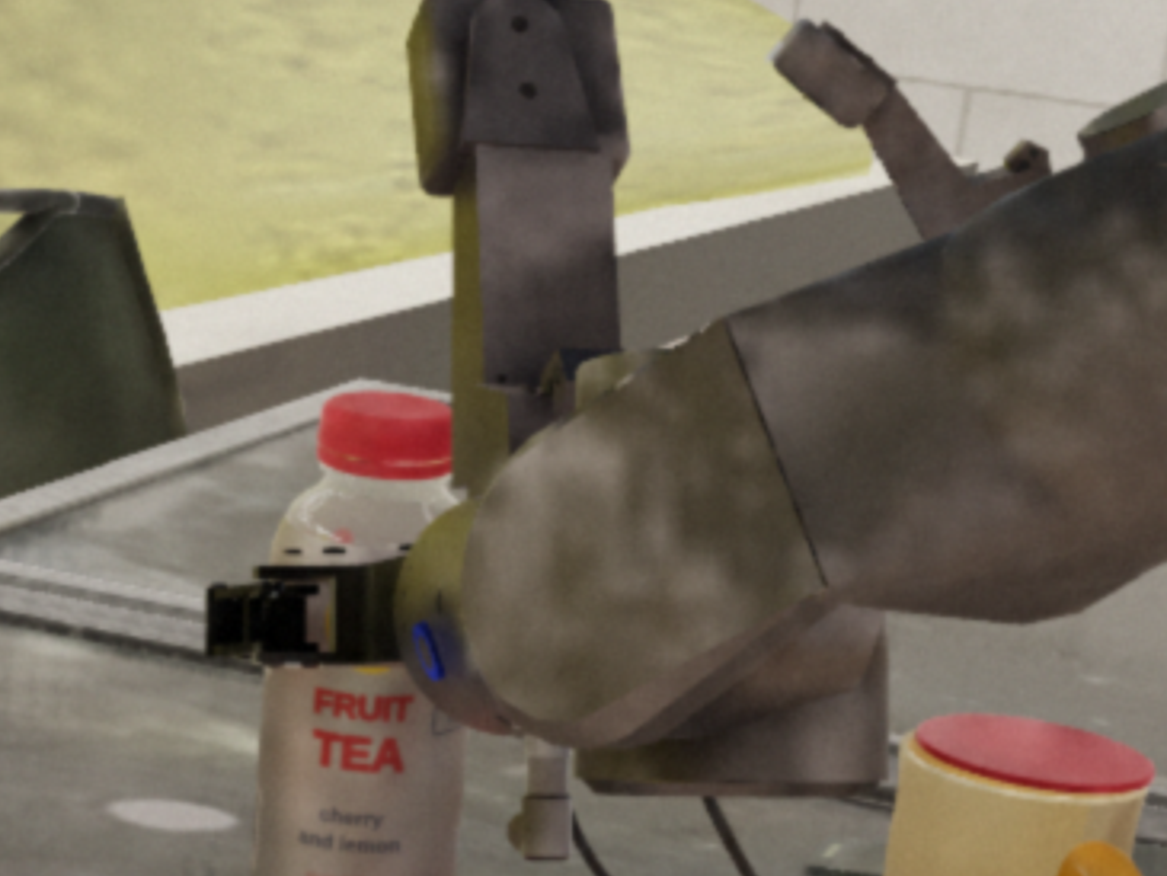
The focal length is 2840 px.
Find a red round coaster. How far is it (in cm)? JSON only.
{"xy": [1085, 756], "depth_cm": 106.3}
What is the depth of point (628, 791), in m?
0.529
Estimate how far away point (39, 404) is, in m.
2.023
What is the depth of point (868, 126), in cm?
122.4
